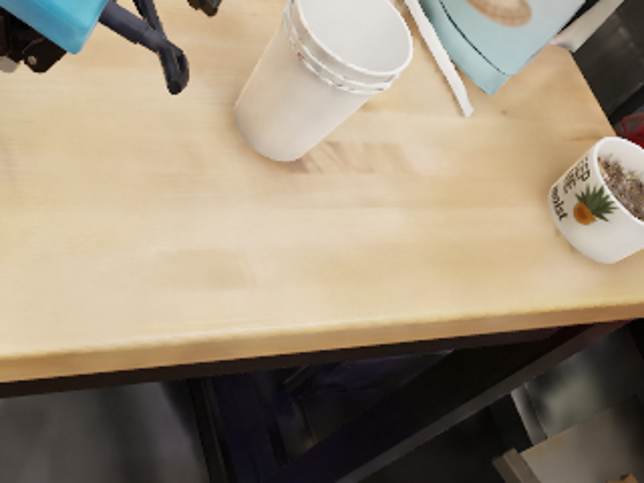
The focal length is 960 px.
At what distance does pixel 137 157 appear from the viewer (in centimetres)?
56.2

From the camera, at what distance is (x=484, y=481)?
1.839 meters

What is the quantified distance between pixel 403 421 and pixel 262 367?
0.357 m

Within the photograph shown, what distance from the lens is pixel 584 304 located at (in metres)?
0.710

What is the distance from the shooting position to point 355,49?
24.00 inches

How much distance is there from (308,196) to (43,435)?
1.051 meters

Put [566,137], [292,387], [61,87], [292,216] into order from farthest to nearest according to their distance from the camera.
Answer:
[292,387] → [566,137] → [292,216] → [61,87]

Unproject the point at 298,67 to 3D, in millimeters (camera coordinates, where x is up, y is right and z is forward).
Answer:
(100, -13, 551)

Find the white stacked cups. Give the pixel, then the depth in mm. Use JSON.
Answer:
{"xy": [296, 91], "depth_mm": 563}

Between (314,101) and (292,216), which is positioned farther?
(292,216)

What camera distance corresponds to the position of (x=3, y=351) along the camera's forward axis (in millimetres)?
460

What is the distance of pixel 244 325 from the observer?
0.543m

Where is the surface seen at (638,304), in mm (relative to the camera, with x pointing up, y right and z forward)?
(-46, 234, 752)

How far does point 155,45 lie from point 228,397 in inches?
40.89

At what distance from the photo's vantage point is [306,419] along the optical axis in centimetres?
169.8

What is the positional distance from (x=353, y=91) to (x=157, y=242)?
0.463 ft

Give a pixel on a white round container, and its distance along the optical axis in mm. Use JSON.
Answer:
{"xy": [572, 196], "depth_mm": 718}

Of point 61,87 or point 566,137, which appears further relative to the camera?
point 566,137

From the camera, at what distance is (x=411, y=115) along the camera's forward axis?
717mm
